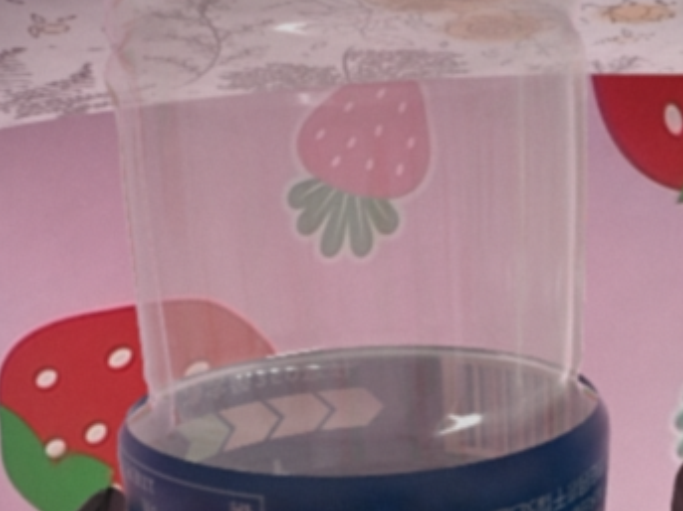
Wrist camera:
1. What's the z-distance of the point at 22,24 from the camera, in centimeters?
15
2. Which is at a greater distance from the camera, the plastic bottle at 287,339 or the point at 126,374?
point at 126,374
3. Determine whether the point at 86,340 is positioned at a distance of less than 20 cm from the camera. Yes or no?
no
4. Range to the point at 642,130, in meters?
0.31
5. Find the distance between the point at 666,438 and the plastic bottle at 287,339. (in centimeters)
32
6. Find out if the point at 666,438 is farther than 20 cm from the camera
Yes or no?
yes
